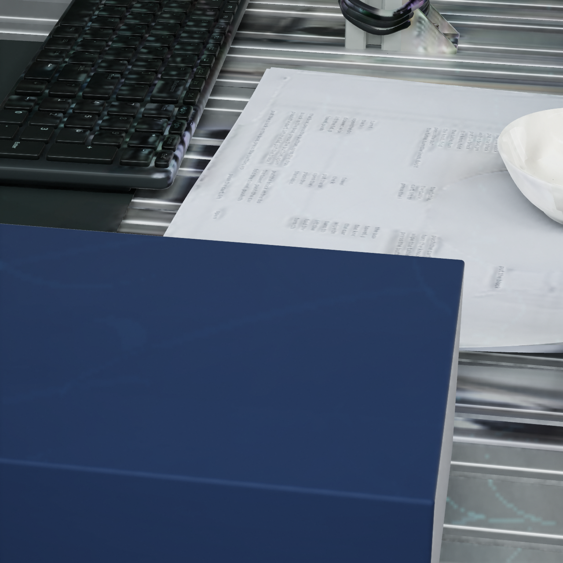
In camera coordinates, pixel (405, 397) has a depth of 54.0 cm.
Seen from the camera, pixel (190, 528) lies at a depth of 51.0 cm.
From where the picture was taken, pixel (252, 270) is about 61.2 cm away.
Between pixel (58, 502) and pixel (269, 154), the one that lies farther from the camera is pixel (269, 154).
